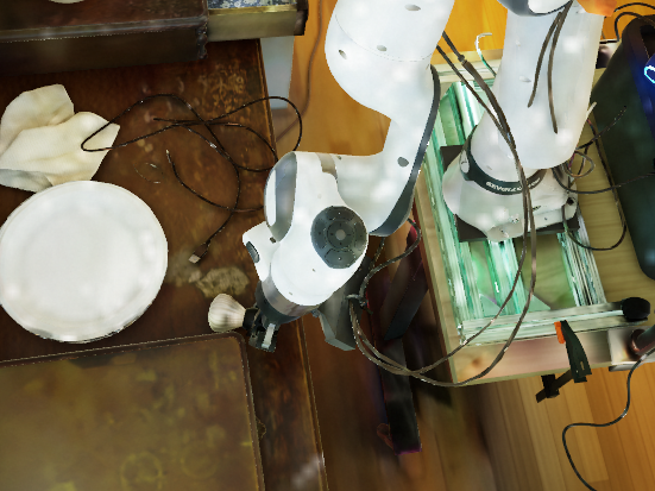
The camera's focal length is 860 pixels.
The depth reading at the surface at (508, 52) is 3.4 feet.
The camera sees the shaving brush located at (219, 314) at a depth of 4.1 feet.
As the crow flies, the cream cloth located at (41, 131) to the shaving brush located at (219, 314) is 1.4 feet.
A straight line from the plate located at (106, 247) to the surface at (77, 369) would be 0.8 feet long.
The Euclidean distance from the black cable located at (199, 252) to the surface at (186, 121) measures 0.8 feet.
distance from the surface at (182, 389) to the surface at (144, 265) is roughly 0.8 feet
